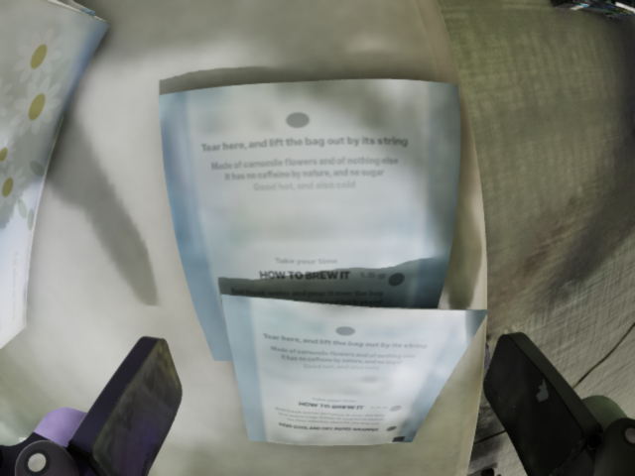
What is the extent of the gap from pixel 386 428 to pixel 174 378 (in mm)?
75

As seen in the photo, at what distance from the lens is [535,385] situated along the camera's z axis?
0.050 metres

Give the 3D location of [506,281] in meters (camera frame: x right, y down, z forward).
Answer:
(0.417, 0.095, 0.575)

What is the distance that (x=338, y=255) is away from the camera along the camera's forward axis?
0.231 ft

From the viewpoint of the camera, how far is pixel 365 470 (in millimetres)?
113

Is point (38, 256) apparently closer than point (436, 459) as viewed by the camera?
Yes

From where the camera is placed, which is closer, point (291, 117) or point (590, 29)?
point (291, 117)

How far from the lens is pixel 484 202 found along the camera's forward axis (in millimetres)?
519

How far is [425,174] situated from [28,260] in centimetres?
13.3

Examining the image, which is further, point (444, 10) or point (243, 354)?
point (444, 10)

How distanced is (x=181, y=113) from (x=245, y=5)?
3.0 centimetres

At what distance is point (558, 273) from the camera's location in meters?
0.572

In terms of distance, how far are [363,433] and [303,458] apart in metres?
0.037

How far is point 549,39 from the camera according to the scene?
0.399 metres

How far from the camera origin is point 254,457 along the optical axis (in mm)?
109

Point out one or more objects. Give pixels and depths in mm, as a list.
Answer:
- tea sachet [280, 356]: 79 mm

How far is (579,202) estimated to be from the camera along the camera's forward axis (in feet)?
1.686

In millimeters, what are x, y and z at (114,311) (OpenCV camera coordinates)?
(-67, 25, 83)
